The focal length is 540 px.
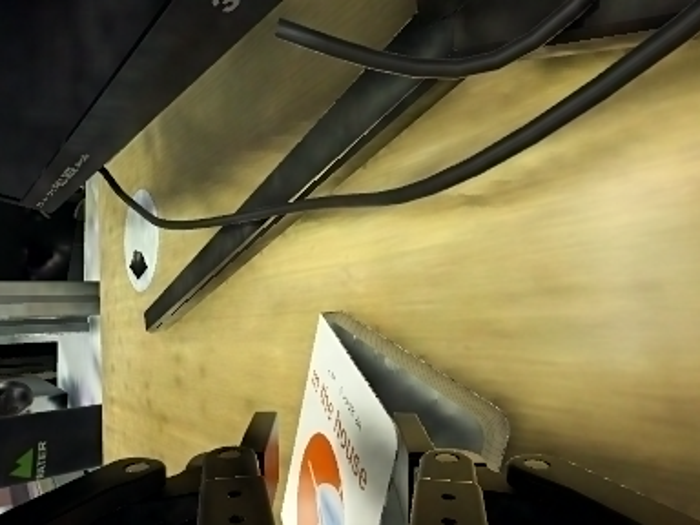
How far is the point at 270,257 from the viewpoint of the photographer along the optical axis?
0.284m

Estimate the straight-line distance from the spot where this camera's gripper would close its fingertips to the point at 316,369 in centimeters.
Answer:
5.8

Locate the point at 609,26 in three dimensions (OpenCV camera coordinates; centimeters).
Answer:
(6.3, -5.8, 13.5)

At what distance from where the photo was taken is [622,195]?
145 millimetres

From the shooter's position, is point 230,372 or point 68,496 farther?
point 230,372

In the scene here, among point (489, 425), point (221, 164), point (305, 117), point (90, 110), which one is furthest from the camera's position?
point (221, 164)

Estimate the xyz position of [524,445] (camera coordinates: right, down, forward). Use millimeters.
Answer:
(53, 56, 166)

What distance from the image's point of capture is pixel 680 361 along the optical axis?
5.27 inches

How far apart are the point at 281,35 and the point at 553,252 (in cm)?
9.7

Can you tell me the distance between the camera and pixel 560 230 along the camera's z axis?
0.158m

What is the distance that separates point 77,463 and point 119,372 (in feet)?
0.636

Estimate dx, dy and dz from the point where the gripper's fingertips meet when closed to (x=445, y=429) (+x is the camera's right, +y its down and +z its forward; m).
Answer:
(0.035, -0.004, 0.005)

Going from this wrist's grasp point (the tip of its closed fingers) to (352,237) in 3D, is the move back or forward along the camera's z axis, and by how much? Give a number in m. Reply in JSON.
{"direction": "forward", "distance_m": 0.064}

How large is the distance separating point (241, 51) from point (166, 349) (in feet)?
0.727

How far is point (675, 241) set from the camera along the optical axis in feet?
0.443

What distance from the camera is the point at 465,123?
0.606 ft

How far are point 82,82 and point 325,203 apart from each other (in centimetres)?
11.0

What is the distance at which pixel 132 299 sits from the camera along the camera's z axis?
46.7cm

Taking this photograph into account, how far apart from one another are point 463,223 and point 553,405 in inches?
2.52

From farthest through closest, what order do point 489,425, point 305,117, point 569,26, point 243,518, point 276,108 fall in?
point 276,108 → point 305,117 → point 489,425 → point 569,26 → point 243,518

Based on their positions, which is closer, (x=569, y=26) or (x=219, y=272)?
(x=569, y=26)

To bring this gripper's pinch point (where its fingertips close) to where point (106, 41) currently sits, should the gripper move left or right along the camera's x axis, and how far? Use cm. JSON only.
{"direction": "left", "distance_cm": 7.9}

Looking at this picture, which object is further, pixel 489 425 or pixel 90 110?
pixel 90 110

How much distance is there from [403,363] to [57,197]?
0.309m

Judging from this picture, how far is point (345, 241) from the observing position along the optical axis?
23.5 cm

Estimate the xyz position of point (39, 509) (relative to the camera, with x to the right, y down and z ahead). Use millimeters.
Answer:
(-55, 44, 93)

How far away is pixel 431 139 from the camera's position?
0.645 ft
